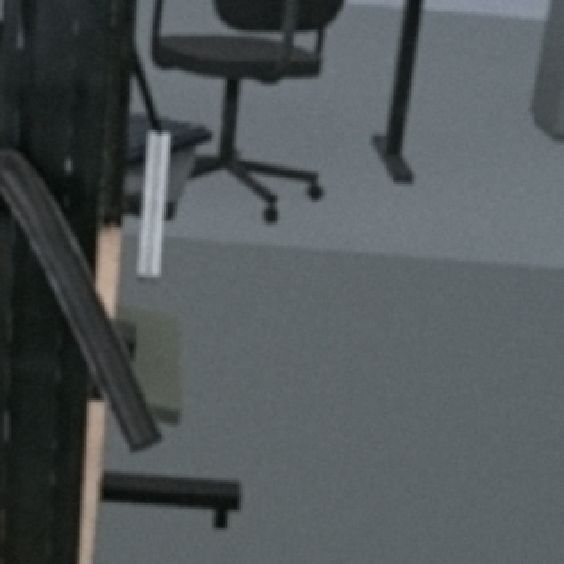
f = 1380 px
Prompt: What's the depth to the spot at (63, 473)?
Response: About 56.6 cm

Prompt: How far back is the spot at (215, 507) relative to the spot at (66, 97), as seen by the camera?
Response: About 182.8 cm

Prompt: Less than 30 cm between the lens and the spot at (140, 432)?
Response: No

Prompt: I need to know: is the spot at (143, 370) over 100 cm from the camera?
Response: Yes

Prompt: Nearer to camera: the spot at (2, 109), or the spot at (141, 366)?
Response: The spot at (2, 109)

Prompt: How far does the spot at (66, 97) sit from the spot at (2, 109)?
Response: About 2.4 cm

